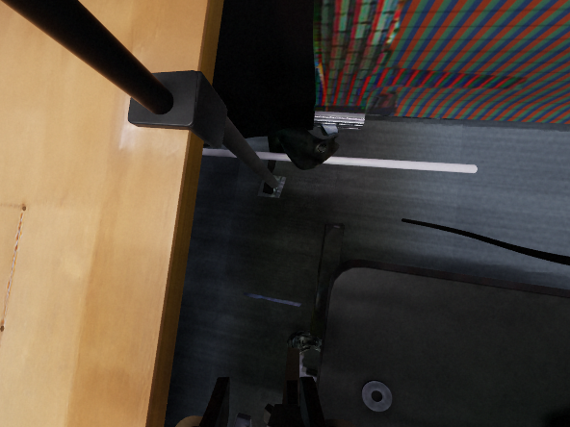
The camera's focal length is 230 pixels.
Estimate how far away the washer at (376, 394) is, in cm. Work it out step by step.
Actual span ≈ 2.0 cm
Opposite edges: (376, 380), (376, 411)
Apparent span = 411 - 380 = 31 px
Distance from the camera = focal length × actual span / apparent span = 230 × 2.0 / 31 = 14.8 cm
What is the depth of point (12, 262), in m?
0.197
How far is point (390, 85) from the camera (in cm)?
68.4
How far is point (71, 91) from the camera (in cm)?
20.0
